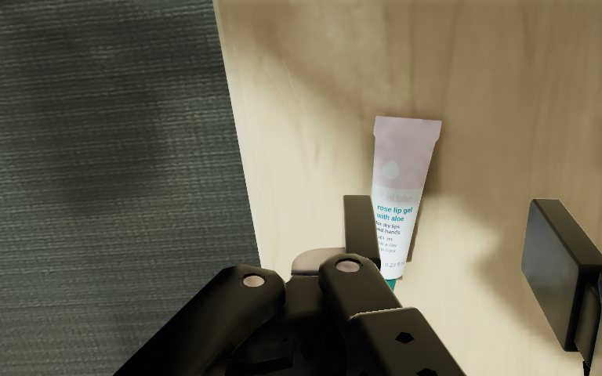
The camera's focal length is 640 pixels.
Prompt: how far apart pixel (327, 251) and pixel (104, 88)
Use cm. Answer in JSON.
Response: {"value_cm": 99.0}

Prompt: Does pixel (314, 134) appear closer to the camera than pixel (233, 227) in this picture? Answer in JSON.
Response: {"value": true}

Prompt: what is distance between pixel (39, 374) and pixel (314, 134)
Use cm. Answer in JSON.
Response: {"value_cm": 139.1}

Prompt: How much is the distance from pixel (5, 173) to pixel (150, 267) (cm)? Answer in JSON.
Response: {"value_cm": 31.6}

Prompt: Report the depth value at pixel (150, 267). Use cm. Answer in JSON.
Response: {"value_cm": 124.3}

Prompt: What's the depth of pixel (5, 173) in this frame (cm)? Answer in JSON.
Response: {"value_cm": 115.4}

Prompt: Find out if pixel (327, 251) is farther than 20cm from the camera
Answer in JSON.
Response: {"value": false}

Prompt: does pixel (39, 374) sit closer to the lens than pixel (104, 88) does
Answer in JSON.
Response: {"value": false}

